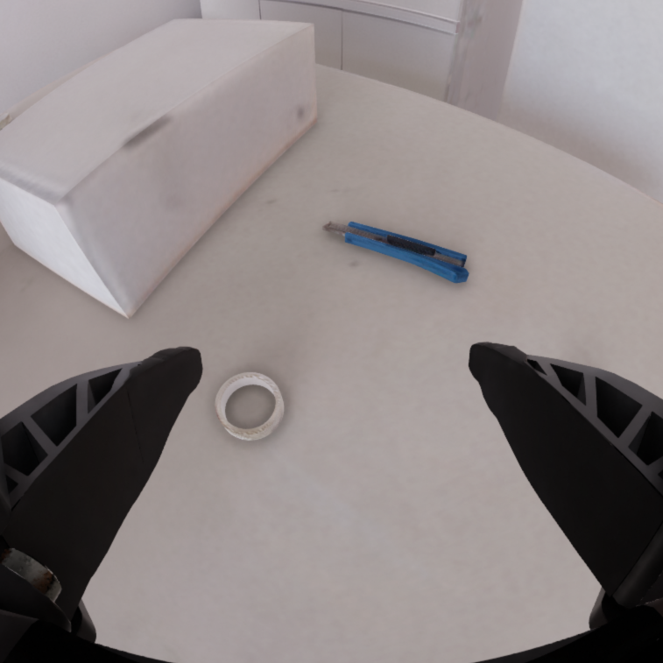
Teleop question: on the wrist feed, do I drive up or down to aim at the clear tape roll at (277, 417)? down
In which lateral direction, left or right, does the clear tape roll at (277, 417) sit relative to the gripper? left
What two moves in the plane at right angles to the fingers would put the TCP in line with the white box at (149, 109) (inches)? Just the number. Positive means right and down. (-5.6, -4.4)
Which one is less far from the gripper tips: the blue box cutter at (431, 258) or the point at (70, 137)? blue box cutter
